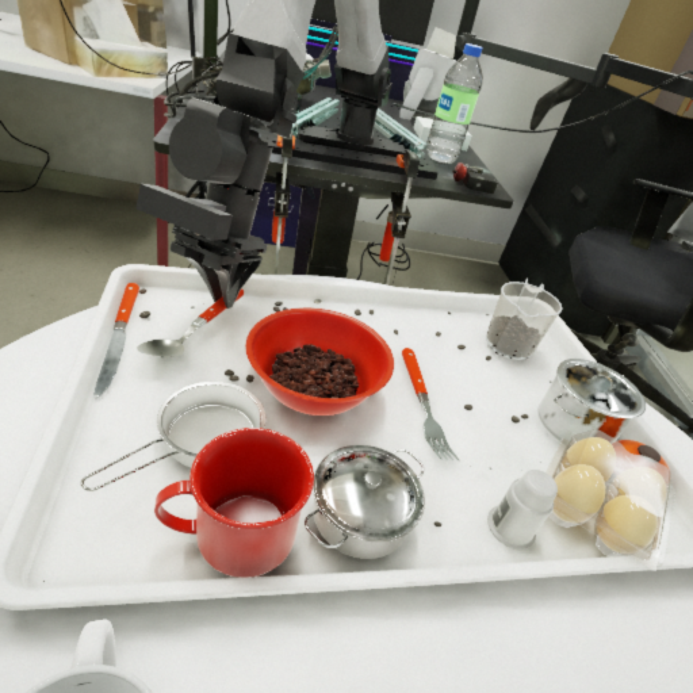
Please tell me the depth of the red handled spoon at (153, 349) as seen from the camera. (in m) 0.549
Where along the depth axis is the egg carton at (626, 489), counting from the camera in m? 0.437
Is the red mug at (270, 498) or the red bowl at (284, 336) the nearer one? red mug
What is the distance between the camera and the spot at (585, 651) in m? 0.394
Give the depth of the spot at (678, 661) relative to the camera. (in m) 0.402
